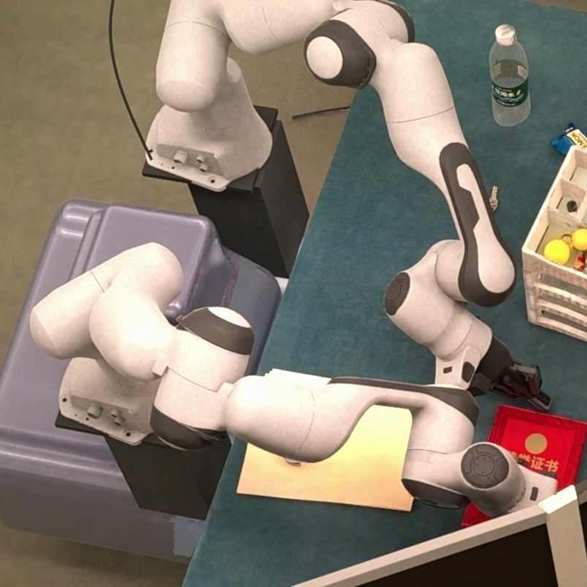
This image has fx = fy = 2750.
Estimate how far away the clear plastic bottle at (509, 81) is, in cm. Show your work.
Physical span ~ 6.4 cm
Endpoints: (490, 83), (528, 80)
Apparent span = sqrt((528 - 490)**2 + (83 - 80)**2) = 38 px
Depth = focal length * physical span / apparent span = 2750 * 6.4 / 38 = 463.2 cm
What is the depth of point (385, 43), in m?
4.312
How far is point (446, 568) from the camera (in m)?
3.370
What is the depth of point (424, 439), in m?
4.154
